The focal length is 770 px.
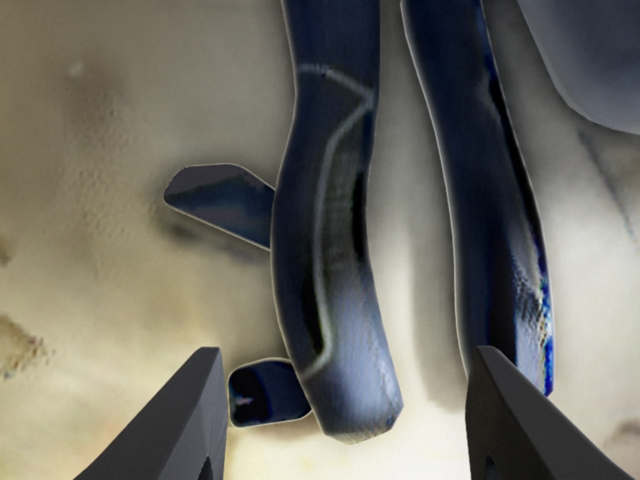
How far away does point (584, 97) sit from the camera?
6.94 inches

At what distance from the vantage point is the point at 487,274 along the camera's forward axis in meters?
0.17

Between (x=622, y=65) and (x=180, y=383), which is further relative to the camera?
(x=622, y=65)

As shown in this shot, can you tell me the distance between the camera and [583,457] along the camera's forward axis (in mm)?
75

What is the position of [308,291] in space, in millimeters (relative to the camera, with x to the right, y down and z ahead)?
(-2, 11, 164)

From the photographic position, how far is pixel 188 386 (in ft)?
0.30

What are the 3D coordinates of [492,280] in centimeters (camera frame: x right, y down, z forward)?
(3.9, 0.9, 17.2)

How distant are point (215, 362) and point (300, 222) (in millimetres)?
67

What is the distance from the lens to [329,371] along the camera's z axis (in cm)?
16.3

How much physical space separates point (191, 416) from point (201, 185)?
4.03 inches

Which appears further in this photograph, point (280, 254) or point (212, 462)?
point (280, 254)

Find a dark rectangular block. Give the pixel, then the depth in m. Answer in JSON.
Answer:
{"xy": [195, 194], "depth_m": 0.182}

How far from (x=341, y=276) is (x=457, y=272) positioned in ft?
0.10

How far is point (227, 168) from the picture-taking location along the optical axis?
0.18 m

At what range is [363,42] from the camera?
17.2 centimetres

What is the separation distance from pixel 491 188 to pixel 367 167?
29mm

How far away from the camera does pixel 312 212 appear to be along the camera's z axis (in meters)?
0.17

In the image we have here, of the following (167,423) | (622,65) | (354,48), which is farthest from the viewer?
(354,48)
